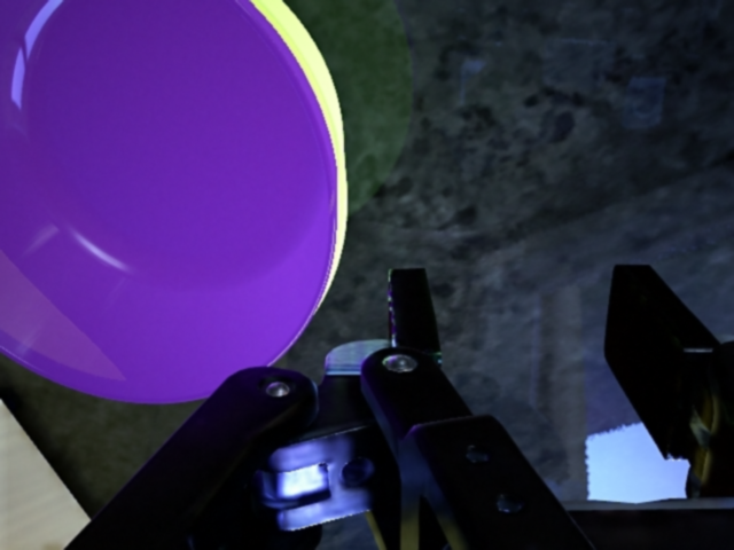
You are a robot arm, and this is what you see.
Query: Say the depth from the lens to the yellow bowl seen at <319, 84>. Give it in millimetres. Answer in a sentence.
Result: The estimated depth of the yellow bowl seen at <319, 84> from the camera is 179 millimetres.
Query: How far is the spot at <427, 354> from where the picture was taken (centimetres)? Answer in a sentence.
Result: The spot at <427, 354> lies at roughly 12.7 centimetres from the camera.
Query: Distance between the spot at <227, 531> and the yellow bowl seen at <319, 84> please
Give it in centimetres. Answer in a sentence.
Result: A straight line from the spot at <227, 531> to the yellow bowl seen at <319, 84> would be 10.6 centimetres long.
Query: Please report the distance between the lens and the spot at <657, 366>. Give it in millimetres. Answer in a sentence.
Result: In this image, the depth of the spot at <657, 366> is roughly 145 millimetres.
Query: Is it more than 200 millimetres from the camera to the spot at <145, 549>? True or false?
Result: false
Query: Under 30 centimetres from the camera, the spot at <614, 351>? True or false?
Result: true
